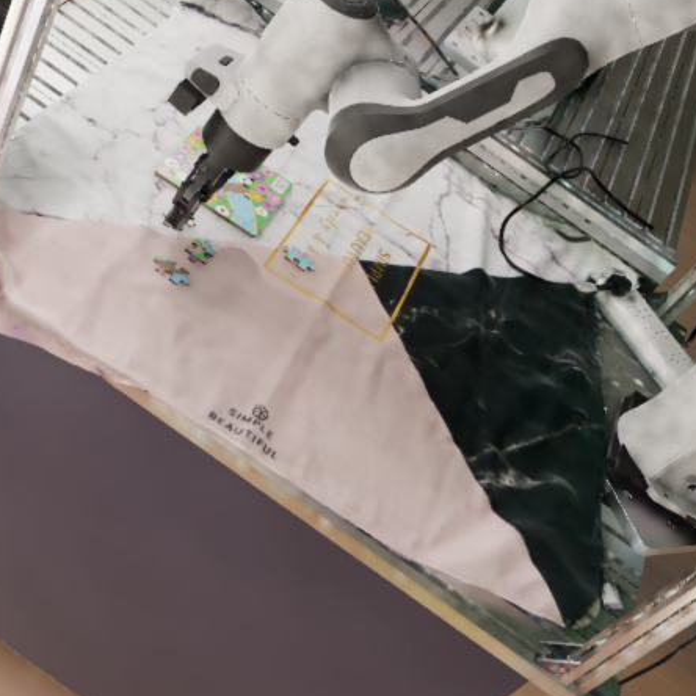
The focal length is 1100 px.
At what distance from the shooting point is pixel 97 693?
1.533 meters

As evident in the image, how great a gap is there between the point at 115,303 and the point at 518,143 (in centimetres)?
83.9

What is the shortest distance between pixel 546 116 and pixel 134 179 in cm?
78.1

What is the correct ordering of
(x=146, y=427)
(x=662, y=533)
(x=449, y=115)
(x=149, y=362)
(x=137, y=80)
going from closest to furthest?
(x=449, y=115) < (x=149, y=362) < (x=146, y=427) < (x=662, y=533) < (x=137, y=80)

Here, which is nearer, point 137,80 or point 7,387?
point 7,387

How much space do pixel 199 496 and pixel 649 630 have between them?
1.655 ft

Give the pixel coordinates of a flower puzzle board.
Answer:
(250, 229)

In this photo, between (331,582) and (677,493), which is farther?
(677,493)

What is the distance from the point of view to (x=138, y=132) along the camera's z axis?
1391mm

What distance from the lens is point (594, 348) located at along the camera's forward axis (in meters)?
1.581

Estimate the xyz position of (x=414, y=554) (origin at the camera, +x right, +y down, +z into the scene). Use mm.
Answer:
(69, 213, 1138)

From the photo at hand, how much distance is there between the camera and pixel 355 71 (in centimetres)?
109.3

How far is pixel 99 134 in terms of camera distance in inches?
53.02

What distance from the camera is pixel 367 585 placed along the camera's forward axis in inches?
48.52

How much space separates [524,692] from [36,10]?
1.637m

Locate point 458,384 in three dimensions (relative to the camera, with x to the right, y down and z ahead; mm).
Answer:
(136, 45, 1361)

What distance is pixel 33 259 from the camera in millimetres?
1147

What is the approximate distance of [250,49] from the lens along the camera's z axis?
5.476 feet
